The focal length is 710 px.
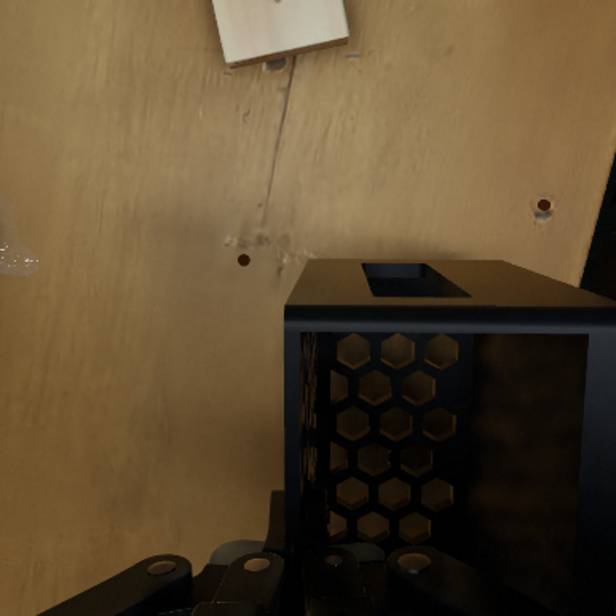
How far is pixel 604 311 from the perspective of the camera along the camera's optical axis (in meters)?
0.155

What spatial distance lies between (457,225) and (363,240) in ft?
0.138

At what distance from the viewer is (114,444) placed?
330 millimetres

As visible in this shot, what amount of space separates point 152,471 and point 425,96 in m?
0.210

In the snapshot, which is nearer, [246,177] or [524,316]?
[524,316]

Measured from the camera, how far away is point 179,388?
0.325 metres

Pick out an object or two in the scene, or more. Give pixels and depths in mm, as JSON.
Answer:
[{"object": "black holder", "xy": [541, 391], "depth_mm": 189}]

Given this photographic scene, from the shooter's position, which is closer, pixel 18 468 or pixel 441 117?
pixel 441 117

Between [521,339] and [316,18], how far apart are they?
0.161 meters

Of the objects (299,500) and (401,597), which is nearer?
(401,597)

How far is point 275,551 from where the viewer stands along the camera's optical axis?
0.160m

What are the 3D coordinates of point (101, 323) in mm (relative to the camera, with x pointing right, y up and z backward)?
(-94, -7, -322)

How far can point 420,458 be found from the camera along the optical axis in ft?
1.075

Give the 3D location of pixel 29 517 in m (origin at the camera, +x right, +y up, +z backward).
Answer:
(-0.133, -0.100, -0.335)

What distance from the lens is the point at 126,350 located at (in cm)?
32.4

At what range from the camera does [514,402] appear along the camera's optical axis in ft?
0.714

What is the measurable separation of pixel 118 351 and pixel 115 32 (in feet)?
0.456

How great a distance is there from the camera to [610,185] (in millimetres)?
1155
